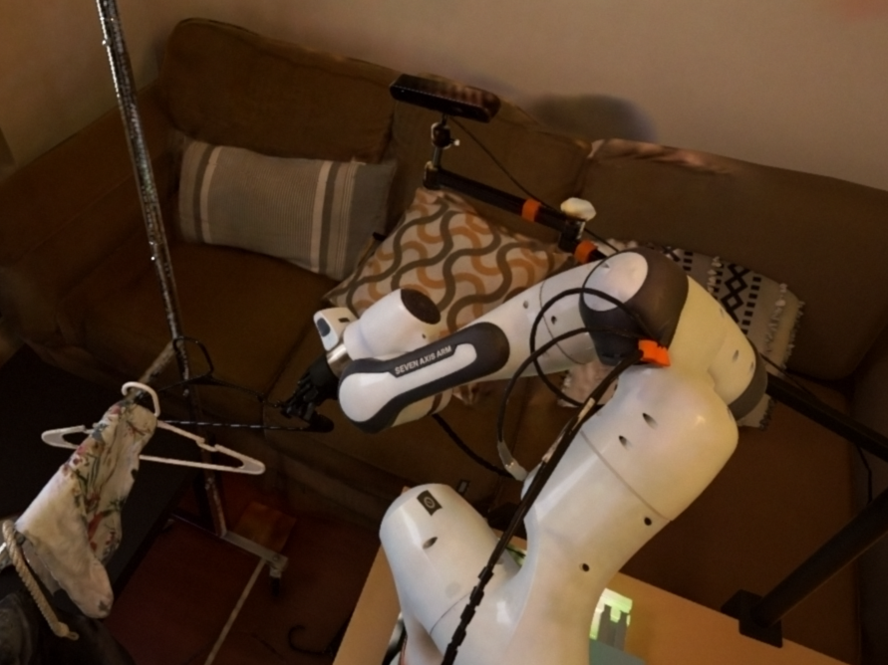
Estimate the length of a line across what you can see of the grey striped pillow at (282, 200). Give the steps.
Real span ≈ 27.5 cm
Edge pixels: (274, 256), (289, 158)
Span in the image = √((289 − 274)² + (256 − 158)²) = 99 px
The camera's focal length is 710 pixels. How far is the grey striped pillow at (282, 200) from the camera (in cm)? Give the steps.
Depth = focal length × real span ÷ span in the image = 710 × 27.5 ÷ 99 = 197.2 cm
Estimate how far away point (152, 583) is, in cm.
178.5
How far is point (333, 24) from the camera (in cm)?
220.4
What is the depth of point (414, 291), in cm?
101.6
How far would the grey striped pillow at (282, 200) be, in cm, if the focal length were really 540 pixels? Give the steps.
Depth = focal length × real span ÷ span in the image = 540 × 27.5 ÷ 99 = 150.0 cm
